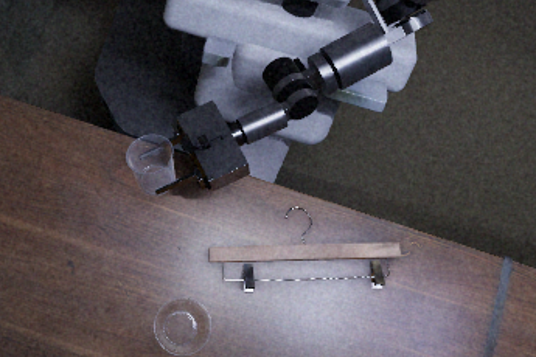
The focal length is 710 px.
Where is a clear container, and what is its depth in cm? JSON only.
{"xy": [177, 322], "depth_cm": 125.3}
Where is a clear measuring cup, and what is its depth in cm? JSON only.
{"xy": [146, 179], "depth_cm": 118.7}
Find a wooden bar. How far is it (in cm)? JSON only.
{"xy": [264, 255], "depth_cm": 128.7}
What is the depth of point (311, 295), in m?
1.287
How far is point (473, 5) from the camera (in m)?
2.472
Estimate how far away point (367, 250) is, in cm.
130.4
